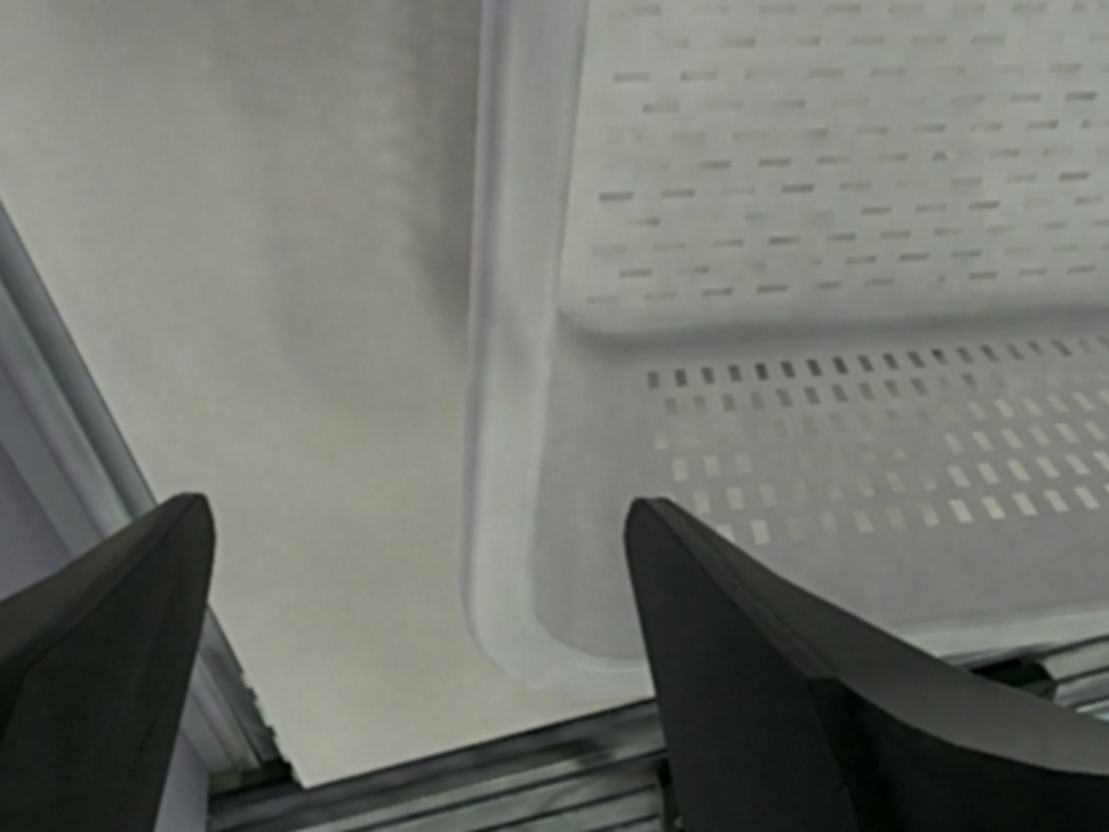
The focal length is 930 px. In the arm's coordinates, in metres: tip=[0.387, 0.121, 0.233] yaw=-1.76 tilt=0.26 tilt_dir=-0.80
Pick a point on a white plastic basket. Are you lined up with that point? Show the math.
White plastic basket: at (559, 71)
Going straight down, the gripper lands at: (360, 130)
Error right in the picture ≈ 0.024 m
Error up in the picture ≈ 0.051 m
Picture right, in the arm's axes = (cos(yaw), sin(yaw)) = (cos(-1.76), sin(-1.76)) = (-0.188, -0.982)
Picture up, in the arm's axes = (-sin(yaw), cos(yaw)) = (0.982, -0.188)
Move = error right × picture right + error up × picture up = 0.024 × (-0.188, -0.982) + 0.051 × (0.982, -0.188) = (0.046, -0.033) m
Goal = tip + move = (0.387, 0.121) + (0.046, -0.033) = (0.433, 0.088) m
Length of the move = √(0.046² + (-0.033)²) = 0.057 m
Lined up (within 0.02 m)? 0.057 ≥ 0.02, so no
